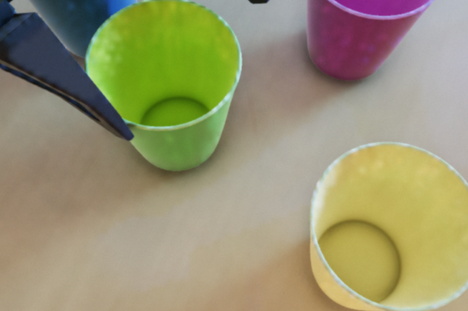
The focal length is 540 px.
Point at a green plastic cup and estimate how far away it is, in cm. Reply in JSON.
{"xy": [167, 47], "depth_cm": 30.8}
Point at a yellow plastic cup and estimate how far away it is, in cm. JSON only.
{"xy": [411, 227], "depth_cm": 29.1}
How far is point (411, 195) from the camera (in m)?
0.276
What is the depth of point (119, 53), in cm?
29.2
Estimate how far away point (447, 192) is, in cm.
25.4
